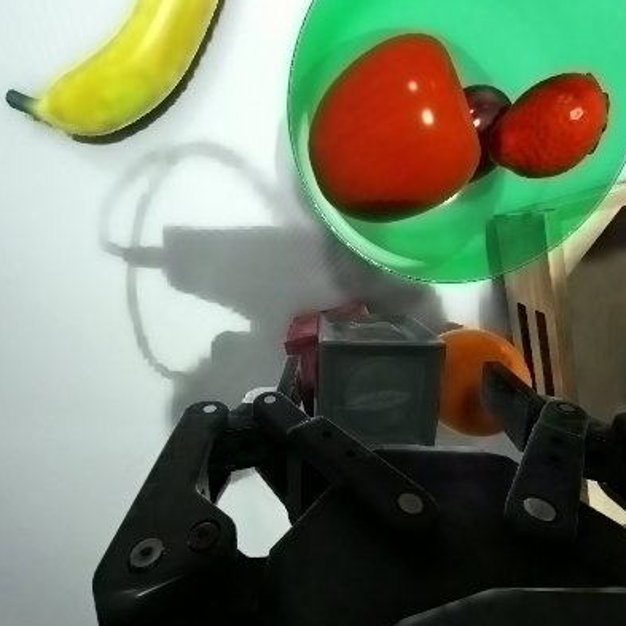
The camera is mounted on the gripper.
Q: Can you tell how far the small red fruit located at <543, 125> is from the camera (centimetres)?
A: Approximately 13.3 centimetres.
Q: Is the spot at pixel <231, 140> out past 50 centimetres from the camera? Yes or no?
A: No.
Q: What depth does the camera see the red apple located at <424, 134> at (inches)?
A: 4.6 inches from the camera.
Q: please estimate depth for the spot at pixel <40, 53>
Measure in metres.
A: Roughly 0.208 metres from the viewpoint.
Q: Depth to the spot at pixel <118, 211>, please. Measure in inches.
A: The depth is 9.2 inches.
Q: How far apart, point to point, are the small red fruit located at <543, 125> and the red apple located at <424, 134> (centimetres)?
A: My estimate is 6.3 centimetres.
